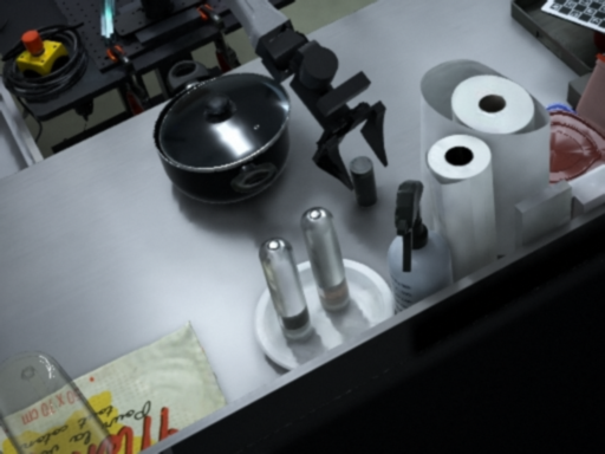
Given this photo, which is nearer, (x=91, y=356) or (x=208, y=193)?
(x=91, y=356)

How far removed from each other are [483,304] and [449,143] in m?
0.272

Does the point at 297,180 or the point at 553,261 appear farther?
the point at 297,180

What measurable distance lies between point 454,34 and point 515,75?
0.174 metres

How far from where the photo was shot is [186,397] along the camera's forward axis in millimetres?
1656

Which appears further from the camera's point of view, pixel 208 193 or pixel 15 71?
pixel 15 71

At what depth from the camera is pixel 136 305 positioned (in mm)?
1801

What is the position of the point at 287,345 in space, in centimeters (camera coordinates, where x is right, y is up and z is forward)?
(-2.4, -19.1, 169.4)

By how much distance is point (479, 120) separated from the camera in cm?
156.0

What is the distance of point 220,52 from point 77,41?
0.995ft

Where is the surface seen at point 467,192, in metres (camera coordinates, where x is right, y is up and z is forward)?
(0.237, 0.050, 1.514)

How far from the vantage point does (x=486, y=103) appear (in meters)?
1.602

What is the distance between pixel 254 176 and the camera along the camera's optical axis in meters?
1.803

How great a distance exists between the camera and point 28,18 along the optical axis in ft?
7.632

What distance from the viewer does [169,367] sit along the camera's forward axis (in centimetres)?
169.9

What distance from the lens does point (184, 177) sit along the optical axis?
1.864 meters

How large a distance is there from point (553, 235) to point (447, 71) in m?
0.305

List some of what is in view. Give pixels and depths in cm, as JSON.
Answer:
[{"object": "black cylindrical container", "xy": [365, 194], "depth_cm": 183.1}, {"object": "black pot", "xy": [241, 180], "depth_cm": 179.8}, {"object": "glass lid", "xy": [220, 116], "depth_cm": 186.2}]
